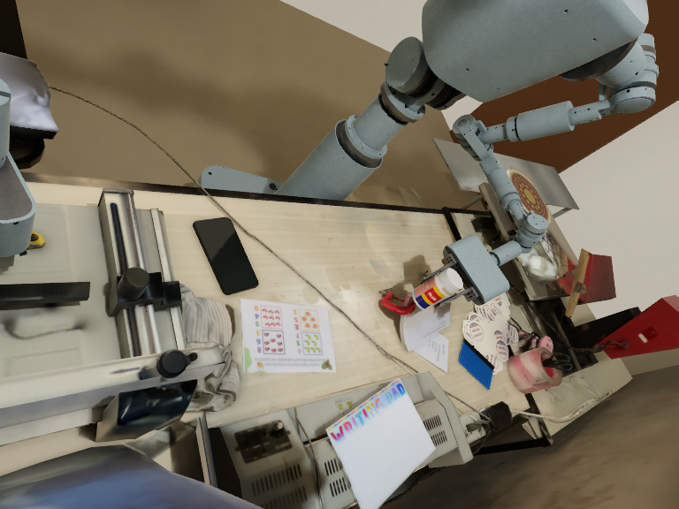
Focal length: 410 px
Which is further off, the black phone at <225, 237> or the blue squeegee at <485, 371>?
Answer: The blue squeegee.
What is the Euclidean distance between the blue squeegee at <485, 371> and the white workbook sheet at <271, 342>? No need to be exact.
Answer: Approx. 68 cm.
What's the z-distance of the glossy black block at <141, 415> from the camera? No need to be exact.
Answer: Approx. 49 cm.
What's the distance from my viewpoint to the white workbook sheet at <271, 342>? No need to be exact.
Answer: Approx. 83 cm.
